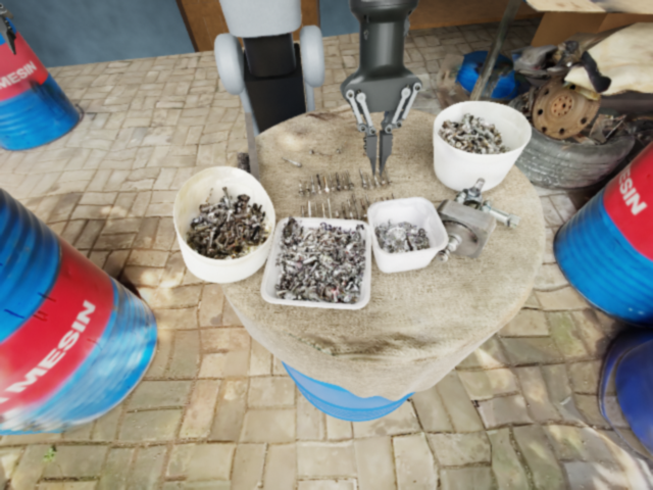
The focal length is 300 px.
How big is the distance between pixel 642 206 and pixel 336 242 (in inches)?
48.10

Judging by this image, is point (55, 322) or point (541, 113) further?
point (541, 113)

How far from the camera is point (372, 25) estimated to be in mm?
304

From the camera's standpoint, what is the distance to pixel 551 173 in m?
1.598

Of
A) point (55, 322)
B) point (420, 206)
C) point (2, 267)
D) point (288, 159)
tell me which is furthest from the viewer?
point (55, 322)

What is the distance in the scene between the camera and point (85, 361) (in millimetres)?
992

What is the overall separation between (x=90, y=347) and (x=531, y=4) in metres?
2.021

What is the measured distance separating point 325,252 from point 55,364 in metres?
0.975

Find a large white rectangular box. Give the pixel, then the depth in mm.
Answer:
(265, 291), 409 mm

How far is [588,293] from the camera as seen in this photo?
4.299 feet

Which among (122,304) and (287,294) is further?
(122,304)

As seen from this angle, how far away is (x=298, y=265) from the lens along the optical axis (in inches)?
17.48

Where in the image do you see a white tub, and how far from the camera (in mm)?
[513, 125], 534 mm

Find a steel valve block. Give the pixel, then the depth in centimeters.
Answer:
[460,222], 43.4 centimeters

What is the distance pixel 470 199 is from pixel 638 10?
4.858 ft

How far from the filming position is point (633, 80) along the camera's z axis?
46.82 inches

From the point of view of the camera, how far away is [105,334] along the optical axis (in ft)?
3.408

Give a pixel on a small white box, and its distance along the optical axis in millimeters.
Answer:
(424,214), 471 millimeters

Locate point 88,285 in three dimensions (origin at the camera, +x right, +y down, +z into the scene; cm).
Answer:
(-77.1, 13.0, 98.6)

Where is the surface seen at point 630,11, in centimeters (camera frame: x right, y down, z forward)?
(118.5, -91.0, 119.1)

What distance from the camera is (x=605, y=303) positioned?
1.273m
